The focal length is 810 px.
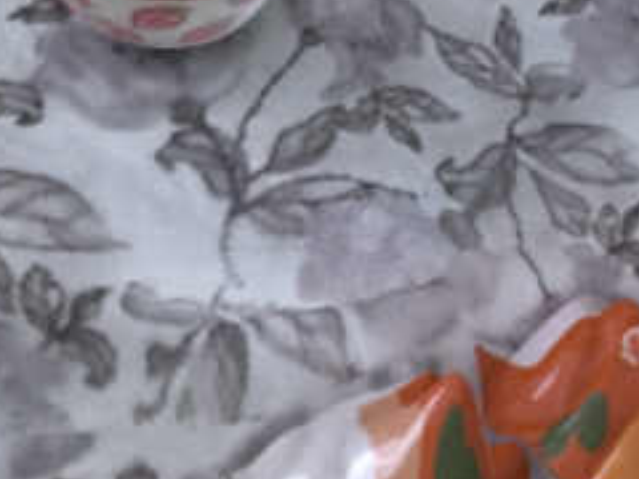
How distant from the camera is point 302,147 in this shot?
31.6 centimetres

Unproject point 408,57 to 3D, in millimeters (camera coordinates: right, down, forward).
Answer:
(37, -75, 336)

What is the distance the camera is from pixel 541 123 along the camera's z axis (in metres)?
0.34

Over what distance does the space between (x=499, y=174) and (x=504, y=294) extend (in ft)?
0.16

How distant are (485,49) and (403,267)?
106 millimetres

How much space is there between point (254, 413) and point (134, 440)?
4.0cm

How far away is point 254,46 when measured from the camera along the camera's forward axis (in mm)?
326

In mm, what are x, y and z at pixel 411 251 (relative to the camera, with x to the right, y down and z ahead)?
(36, 5, 309)

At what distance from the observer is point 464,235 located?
314 millimetres

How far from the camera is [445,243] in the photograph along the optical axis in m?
0.31

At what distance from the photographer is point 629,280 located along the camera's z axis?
0.32m

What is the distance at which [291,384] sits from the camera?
28.7cm

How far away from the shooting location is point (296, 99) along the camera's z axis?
32.2 centimetres

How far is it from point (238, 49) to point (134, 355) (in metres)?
0.13

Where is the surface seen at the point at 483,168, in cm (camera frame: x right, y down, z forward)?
(6.6, -2.8, 32.5)

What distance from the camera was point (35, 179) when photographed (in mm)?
296
